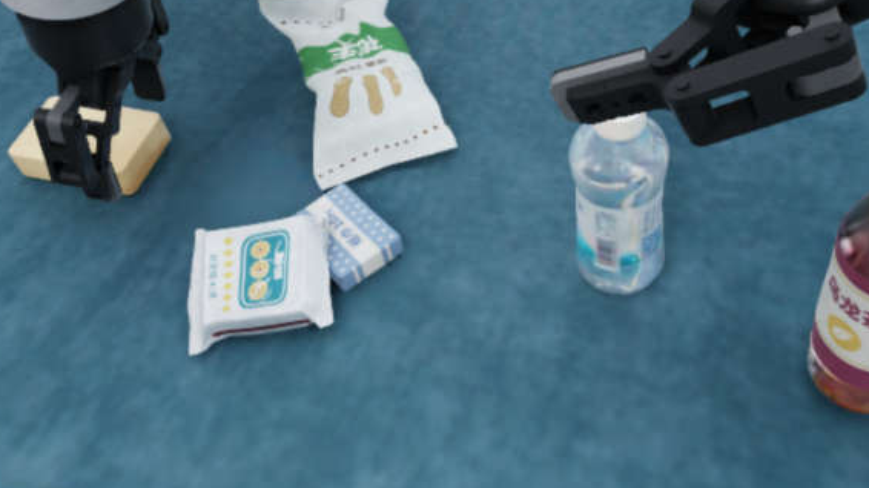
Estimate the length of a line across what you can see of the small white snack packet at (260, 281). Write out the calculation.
Physical size ≈ 10.3 cm
Edges: (189, 293), (328, 270)
Size in the image = √((328 - 189)² + (293 - 270)²) = 141 px
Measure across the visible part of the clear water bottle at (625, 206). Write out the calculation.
Physical size ≈ 5.3 cm
Edges: (575, 209), (661, 204)
Size in the image = √((661 - 575)² + (209 - 204)²) = 86 px
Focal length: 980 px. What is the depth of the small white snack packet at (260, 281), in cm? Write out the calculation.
Depth = focal length × physical size / size in the image = 980 × 10.3 / 141 = 71.6 cm
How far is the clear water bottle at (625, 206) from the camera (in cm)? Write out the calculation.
Depth = focal length × physical size / size in the image = 980 × 5.3 / 86 = 60.4 cm
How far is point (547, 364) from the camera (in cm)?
63.8
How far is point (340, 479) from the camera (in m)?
0.605
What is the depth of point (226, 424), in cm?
64.1
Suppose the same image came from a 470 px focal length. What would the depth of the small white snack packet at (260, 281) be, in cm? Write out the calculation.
Depth = focal length × physical size / size in the image = 470 × 10.3 / 141 = 34.3 cm
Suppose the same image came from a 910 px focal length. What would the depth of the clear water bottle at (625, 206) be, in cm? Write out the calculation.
Depth = focal length × physical size / size in the image = 910 × 5.3 / 86 = 56.1 cm
